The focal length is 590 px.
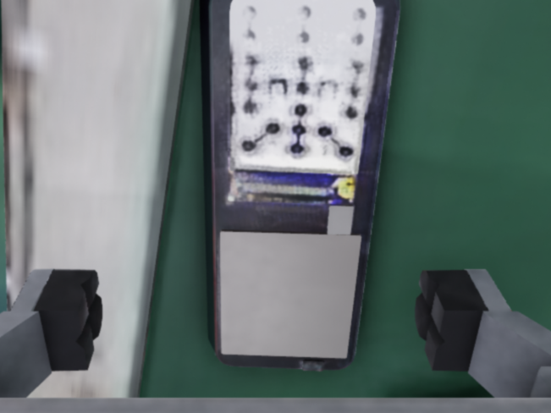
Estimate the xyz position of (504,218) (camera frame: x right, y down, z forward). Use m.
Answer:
(0.071, 0.004, 0.188)

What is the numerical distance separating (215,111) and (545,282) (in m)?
0.125

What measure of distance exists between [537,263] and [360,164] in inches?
2.92

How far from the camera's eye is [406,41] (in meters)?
0.159

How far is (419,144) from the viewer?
175 mm

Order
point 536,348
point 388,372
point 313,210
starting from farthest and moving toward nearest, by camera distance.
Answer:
point 388,372, point 313,210, point 536,348

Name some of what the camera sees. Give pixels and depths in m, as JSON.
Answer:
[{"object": "phone assembly", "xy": [306, 153], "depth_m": 0.164}]

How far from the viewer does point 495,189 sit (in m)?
0.183

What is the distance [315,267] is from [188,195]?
45 millimetres

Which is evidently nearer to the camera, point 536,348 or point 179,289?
point 536,348

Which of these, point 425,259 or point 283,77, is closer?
point 283,77

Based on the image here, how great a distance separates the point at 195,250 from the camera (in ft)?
0.634

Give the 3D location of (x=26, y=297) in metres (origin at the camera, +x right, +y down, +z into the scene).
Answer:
(-0.055, 0.020, 0.128)

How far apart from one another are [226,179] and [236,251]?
0.080ft

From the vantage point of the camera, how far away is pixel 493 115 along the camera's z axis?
170 millimetres

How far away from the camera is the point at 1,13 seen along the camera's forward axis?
0.485ft

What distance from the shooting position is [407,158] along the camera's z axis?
6.97 inches

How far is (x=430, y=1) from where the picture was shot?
154mm
